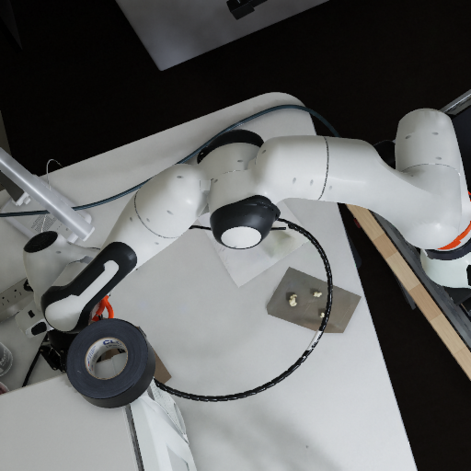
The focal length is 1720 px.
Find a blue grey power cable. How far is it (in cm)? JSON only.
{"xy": [314, 113], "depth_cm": 351.2}
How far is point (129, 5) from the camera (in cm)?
412.1
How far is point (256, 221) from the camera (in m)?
2.900
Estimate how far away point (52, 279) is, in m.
3.205
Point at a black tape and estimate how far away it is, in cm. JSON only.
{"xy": [109, 389], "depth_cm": 300.5}
